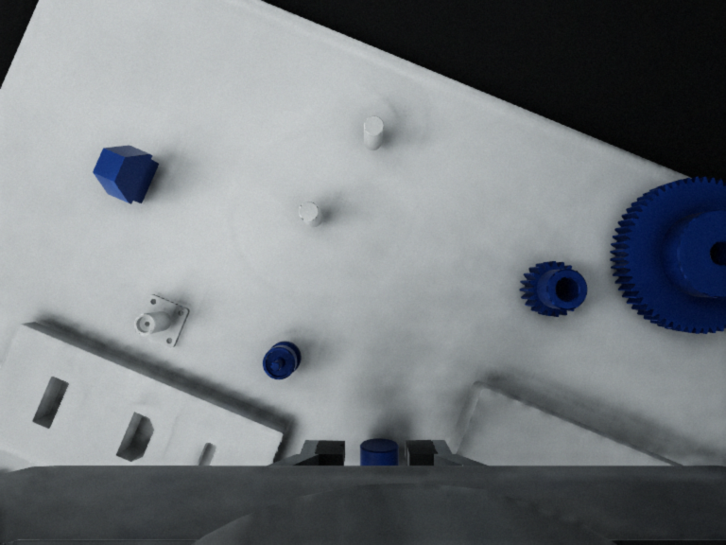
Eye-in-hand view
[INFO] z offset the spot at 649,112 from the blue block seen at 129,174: 2.8 centimetres.
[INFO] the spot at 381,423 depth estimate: 19.2 centimetres.
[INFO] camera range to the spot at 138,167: 17.8 centimetres.
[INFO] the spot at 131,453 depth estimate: 19.0 centimetres.
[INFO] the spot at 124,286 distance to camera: 19.3 centimetres.
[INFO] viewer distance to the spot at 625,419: 19.2 centimetres.
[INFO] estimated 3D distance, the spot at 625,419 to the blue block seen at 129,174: 22.1 centimetres.
